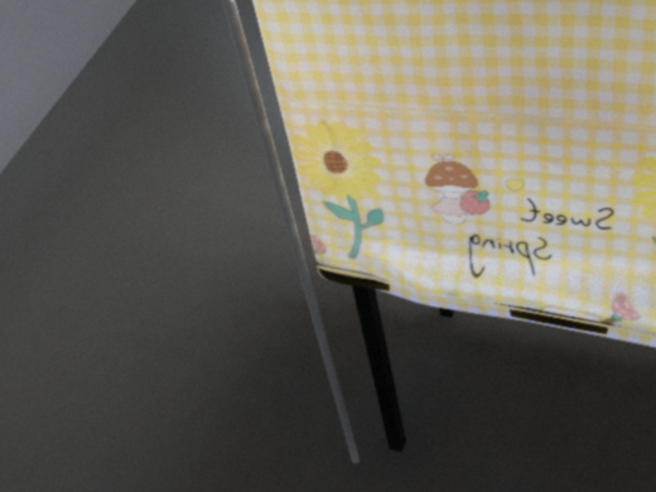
1. Depth of point 191,396 from the viewer?
[a] 16.1 feet [b] 9.5 feet
[b]
2. Farther one, point 411,329 or point 164,230?
[a] point 164,230 [b] point 411,329
[a]
3. Work out how much farther point 237,105 lies from the camera than point 347,464 does.
[a] 1.0 feet [b] 3.9 feet [c] 2.5 feet [d] 1.6 feet
[b]
4. Calculate the distance from point 164,230 to point 463,468.
[a] 4.5 feet [b] 2.2 feet
[a]
